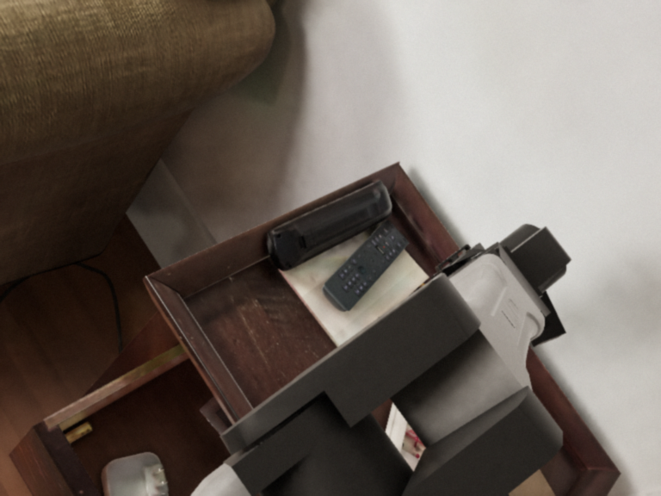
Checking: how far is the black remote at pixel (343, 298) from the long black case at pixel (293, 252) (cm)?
About 7.7 centimetres.
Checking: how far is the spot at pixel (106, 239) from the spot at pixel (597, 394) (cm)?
About 90.6 centimetres.
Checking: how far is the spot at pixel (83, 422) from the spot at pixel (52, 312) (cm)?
About 68.7 centimetres.
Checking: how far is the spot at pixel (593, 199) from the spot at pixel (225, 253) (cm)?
About 44.5 centimetres.
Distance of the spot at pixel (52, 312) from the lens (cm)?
Approximately 134.7 centimetres.
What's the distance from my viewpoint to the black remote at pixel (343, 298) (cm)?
About 80.0 centimetres from the camera.
